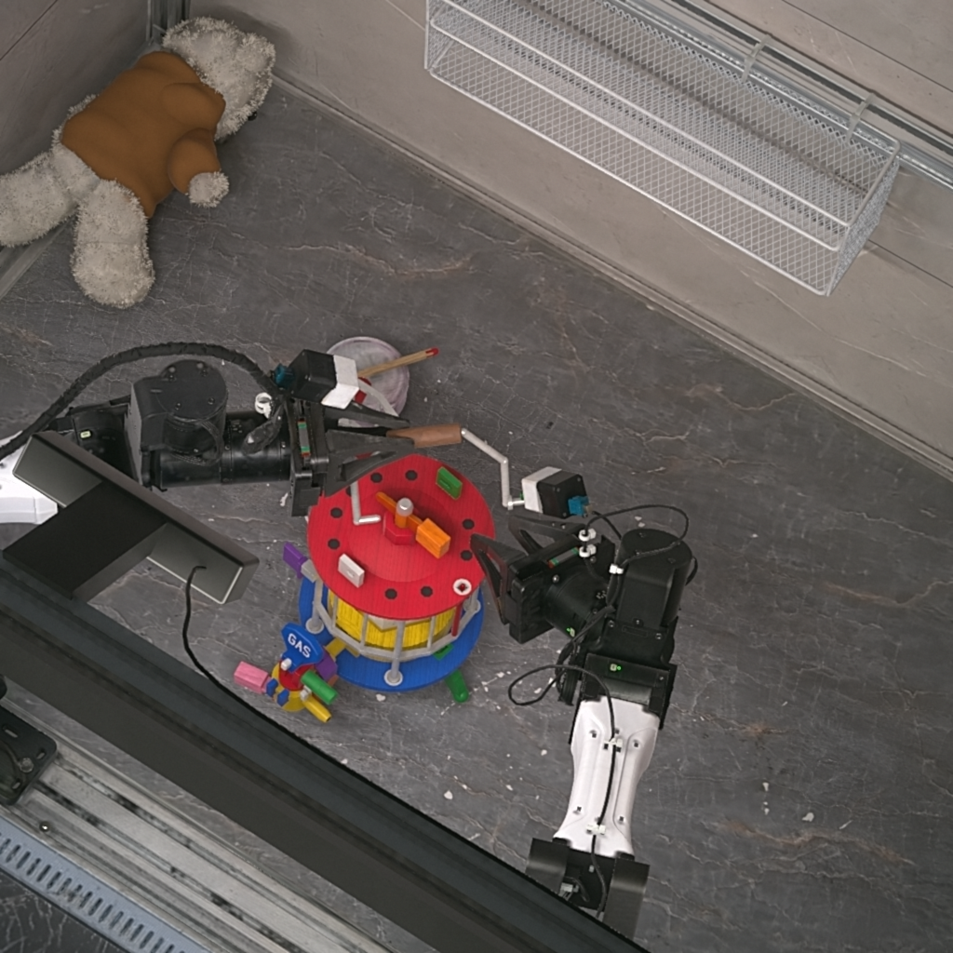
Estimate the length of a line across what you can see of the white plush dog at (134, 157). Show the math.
Real size ~ 26.9 cm
Edge pixels: (73, 236), (236, 27)
Apparent size = sqrt((236 - 73)**2 + (236 - 27)**2) = 265 px
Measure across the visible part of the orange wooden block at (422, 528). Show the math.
Real size ~ 4.5 cm
Edge pixels: (408, 516), (447, 550)
Apparent size = sqrt((447 - 408)**2 + (550 - 516)**2) = 52 px
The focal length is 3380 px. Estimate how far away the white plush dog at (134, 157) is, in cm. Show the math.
Distance = focal length * real size / apparent size = 3380 * 26.9 / 265 = 343.1 cm
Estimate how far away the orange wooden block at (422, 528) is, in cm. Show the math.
Distance = focal length * real size / apparent size = 3380 * 4.5 / 52 = 292.5 cm
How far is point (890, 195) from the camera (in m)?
3.043
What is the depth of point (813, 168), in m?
3.076
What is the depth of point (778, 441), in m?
3.255
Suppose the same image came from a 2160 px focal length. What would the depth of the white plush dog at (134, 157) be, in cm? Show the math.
Distance = focal length * real size / apparent size = 2160 * 26.9 / 265 = 219.3 cm
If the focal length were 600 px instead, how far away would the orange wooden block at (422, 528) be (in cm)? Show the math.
Distance = focal length * real size / apparent size = 600 * 4.5 / 52 = 51.9 cm
